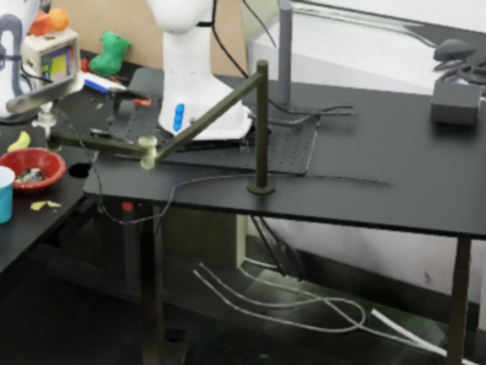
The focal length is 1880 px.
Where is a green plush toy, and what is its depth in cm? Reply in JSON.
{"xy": [111, 49], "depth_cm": 508.4}
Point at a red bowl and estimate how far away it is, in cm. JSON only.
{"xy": [20, 157], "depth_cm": 473.9}
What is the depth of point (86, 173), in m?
4.803
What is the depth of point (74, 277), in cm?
558.1
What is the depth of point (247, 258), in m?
5.694
